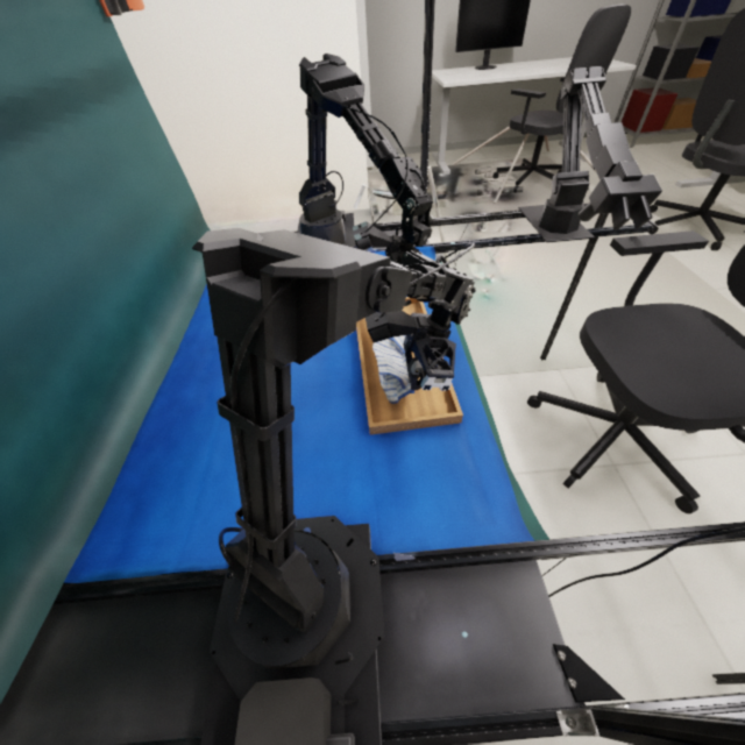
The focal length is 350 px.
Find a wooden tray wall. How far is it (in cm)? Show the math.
Pixel: (449, 419)
Edges: (369, 428), (458, 416)
Size in pixels = sqrt((458 - 369)^2 + (428 - 416)^2) = 90 px
Actual size ≈ 16.1 cm
Depth = focal length * actual size / size in pixels = 350 * 16.1 / 90 = 62.6 cm
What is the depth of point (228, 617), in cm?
36.5
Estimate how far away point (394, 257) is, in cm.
71.8
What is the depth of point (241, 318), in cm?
18.3
